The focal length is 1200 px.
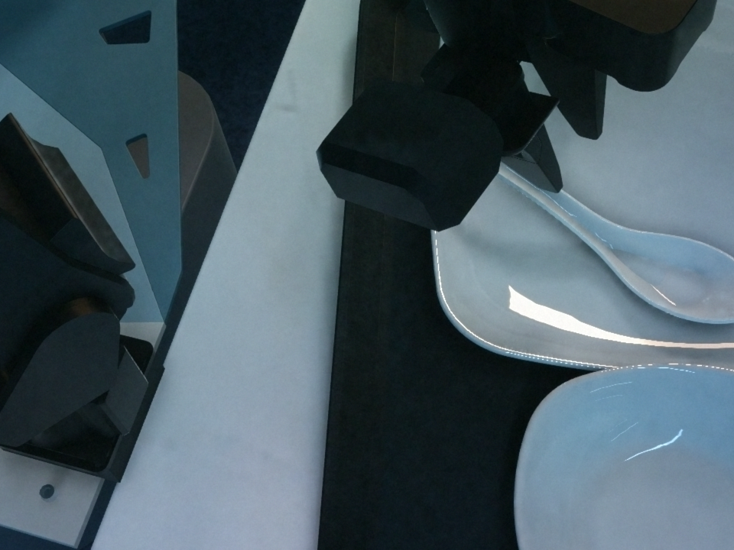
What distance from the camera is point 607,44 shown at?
0.401m

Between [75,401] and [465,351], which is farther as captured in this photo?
[465,351]

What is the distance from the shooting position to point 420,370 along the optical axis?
554 mm

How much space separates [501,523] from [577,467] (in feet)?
0.133

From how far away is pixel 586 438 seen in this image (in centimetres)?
51.6

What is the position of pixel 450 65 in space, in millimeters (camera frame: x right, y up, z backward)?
(31, 77, -444)

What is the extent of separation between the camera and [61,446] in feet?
1.724

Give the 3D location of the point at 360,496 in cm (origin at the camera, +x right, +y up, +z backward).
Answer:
(-0.3, -9.7, -52.6)

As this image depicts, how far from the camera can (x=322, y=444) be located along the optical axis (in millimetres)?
546

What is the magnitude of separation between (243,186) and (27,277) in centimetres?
21.6

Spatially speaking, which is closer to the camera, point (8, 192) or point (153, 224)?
point (8, 192)

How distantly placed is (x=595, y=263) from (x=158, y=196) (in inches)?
8.85

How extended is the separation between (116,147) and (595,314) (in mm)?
267

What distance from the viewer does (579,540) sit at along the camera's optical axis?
0.506 metres

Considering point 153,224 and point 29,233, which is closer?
point 29,233

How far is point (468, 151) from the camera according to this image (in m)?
0.416

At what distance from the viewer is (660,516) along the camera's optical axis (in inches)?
20.06
